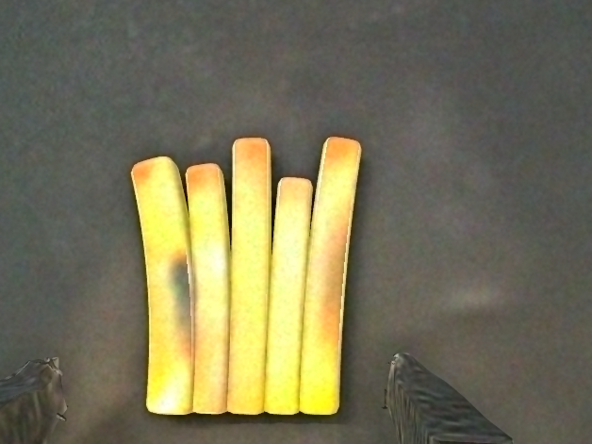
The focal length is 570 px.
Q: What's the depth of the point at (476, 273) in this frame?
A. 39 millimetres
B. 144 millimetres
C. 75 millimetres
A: B.
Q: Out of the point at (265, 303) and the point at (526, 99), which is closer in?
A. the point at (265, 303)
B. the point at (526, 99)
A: A.
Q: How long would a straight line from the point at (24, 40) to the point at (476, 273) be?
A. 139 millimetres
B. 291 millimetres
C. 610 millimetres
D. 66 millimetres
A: A.
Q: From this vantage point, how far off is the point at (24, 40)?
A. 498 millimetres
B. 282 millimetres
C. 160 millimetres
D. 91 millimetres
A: C.
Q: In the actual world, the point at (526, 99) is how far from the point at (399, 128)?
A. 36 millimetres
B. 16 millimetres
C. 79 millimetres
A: A.
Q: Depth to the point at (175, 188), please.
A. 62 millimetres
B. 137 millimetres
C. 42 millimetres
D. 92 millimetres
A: B.
